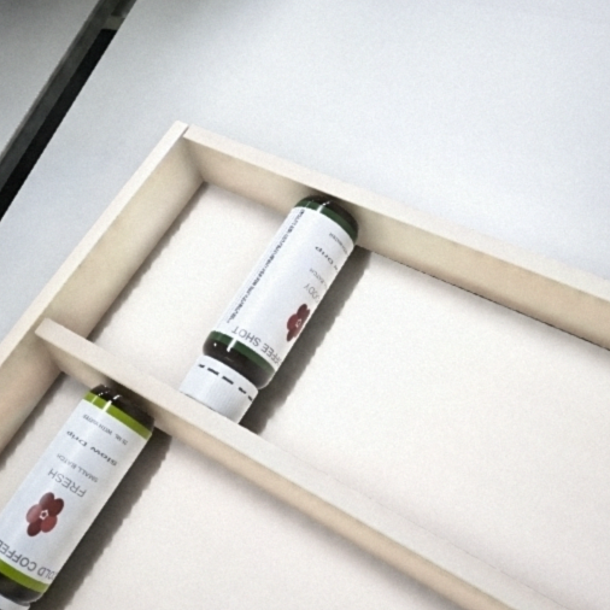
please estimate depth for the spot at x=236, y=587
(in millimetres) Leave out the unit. 240
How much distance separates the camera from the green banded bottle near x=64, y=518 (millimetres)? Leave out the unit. 240
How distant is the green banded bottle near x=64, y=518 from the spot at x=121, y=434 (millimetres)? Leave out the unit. 29
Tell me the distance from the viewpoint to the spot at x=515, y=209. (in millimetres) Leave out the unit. 277
